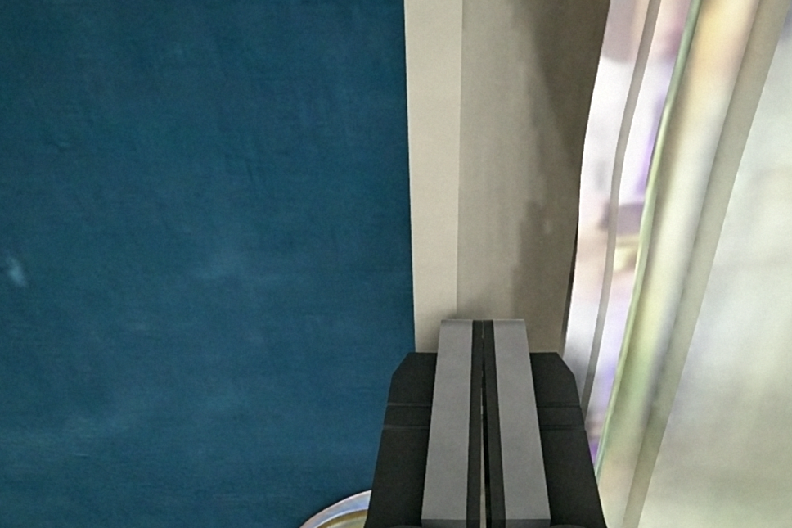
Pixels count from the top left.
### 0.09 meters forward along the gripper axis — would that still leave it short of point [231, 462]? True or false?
false

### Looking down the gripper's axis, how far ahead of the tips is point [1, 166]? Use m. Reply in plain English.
The along-axis distance from the fingertips to point [1, 166] works out to 0.053 meters.

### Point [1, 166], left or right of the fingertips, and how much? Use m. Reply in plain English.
Centering the tool tip on point [1, 166] calls for a sideways translation of 0.106 meters to the left.

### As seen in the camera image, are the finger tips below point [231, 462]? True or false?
False.

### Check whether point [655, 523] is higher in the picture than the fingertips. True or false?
False.

